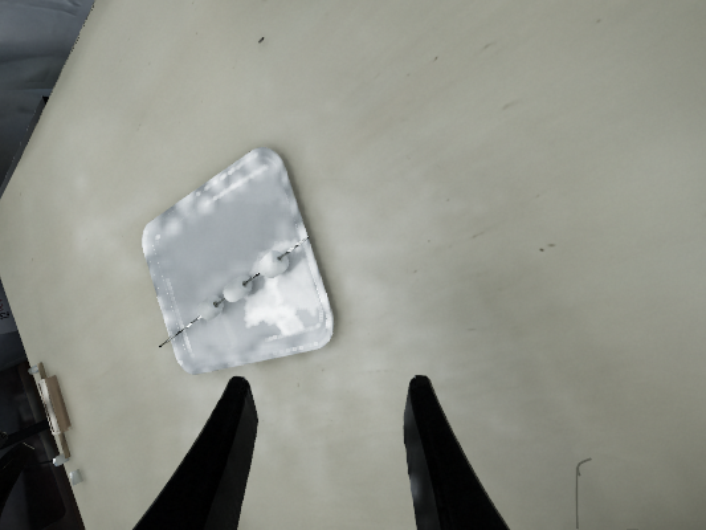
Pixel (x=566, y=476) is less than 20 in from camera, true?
yes
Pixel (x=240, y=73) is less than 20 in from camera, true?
yes
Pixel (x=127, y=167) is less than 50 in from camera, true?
yes
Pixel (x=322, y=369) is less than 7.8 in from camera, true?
no
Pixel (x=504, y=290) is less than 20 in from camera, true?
yes
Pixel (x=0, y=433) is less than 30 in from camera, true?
yes
